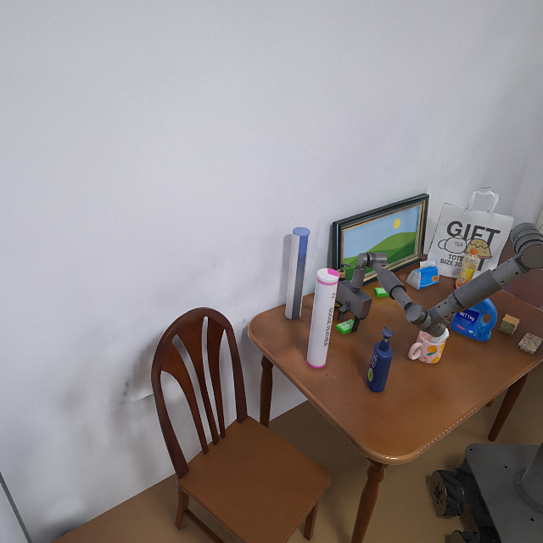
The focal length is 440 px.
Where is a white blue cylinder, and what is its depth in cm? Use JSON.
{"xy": [293, 292], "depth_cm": 178.2}
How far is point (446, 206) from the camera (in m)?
2.058
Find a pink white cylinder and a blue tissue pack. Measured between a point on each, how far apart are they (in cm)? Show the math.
Pink white cylinder: at (320, 336), depth ~ 153.0 cm
Blue tissue pack: at (417, 282), depth ~ 207.5 cm
Offset across the image ~ 54.7 cm
Depth offset = 207.5 - 153.0 = 54.5 cm
Total distance = sqrt(offset across the image**2 + depth offset**2) = sqrt(54.7**2 + 54.5**2) = 77.2 cm
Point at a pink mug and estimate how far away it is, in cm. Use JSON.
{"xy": [433, 350], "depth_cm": 162.7}
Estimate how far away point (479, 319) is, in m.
1.757
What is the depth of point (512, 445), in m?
1.932
